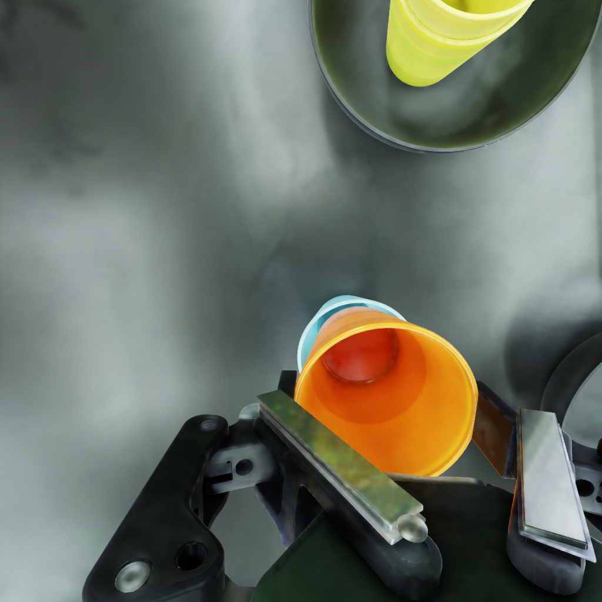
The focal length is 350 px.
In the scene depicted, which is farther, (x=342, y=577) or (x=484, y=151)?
(x=484, y=151)

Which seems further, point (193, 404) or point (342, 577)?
point (193, 404)

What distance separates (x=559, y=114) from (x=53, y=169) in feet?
1.342

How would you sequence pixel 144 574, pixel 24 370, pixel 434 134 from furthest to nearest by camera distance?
pixel 24 370 > pixel 434 134 > pixel 144 574

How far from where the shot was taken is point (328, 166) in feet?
0.925

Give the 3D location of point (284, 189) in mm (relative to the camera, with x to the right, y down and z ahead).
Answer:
(-14, -92, 286)

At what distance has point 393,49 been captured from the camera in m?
0.235

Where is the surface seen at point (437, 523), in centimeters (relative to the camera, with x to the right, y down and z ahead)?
(3.0, 5.0, 7.8)

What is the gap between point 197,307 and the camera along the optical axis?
0.307 metres

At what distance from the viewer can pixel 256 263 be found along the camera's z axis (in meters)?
0.298

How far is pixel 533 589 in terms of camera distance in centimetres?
6.4

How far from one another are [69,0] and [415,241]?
32.9 centimetres

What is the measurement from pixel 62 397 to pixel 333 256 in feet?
0.938

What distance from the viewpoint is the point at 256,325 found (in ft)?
1.011

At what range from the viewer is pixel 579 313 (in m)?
0.296

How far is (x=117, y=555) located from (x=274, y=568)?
0.096ft

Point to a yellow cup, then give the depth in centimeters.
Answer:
[430, 63], 21.7 centimeters

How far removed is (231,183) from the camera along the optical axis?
28.7 cm
